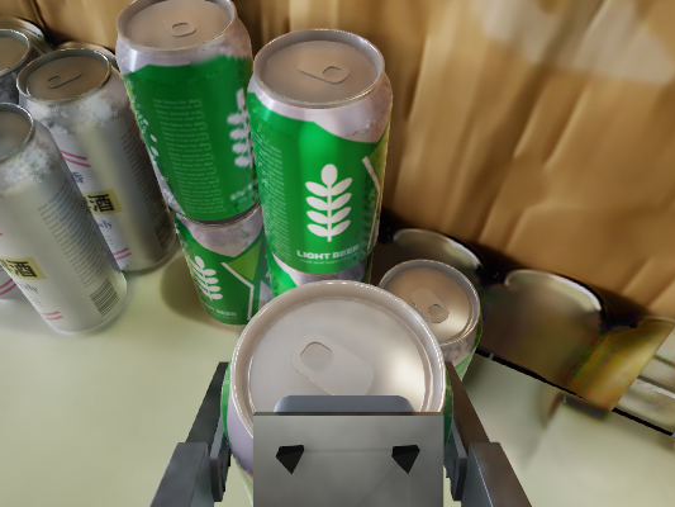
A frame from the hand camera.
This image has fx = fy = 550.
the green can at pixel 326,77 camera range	22.3 cm
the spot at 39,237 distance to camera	31.6 cm
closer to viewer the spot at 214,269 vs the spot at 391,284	the spot at 391,284
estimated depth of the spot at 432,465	7.8 cm
